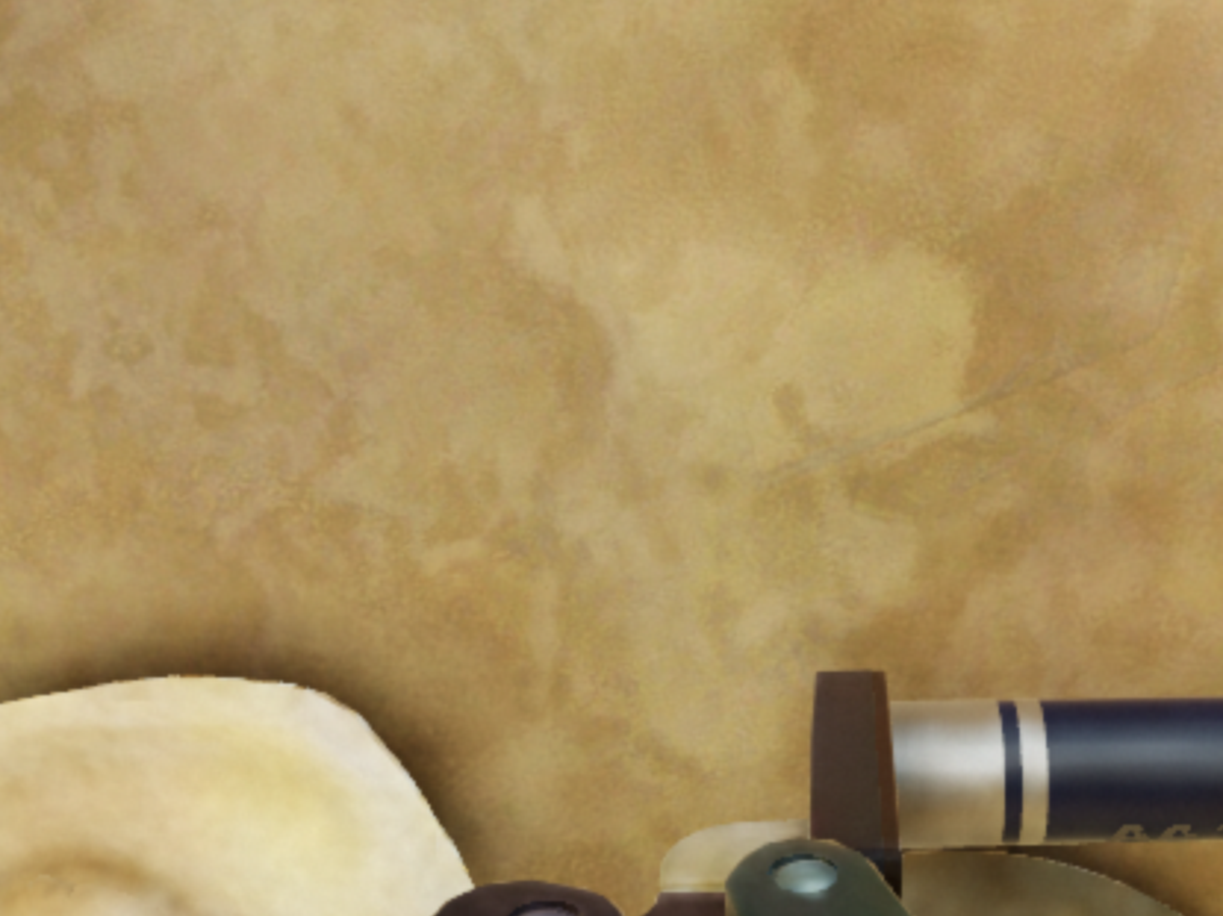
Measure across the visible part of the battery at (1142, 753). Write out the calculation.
True size ≈ 1.4 cm
Endpoints: (1141, 698), (1144, 841)
Apparent size = √((1144 − 1141)² + (841 − 698)²) = 143 px
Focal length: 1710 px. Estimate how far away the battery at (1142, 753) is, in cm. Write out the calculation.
Depth = focal length × true size ÷ apparent size = 1710 × 1.4 ÷ 143 = 16.7 cm
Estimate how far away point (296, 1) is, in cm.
17.6
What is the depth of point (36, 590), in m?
0.192
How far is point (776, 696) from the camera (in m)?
0.197
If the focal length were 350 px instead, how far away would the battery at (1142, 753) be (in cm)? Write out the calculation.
Depth = focal length × true size ÷ apparent size = 350 × 1.4 ÷ 143 = 3.4 cm
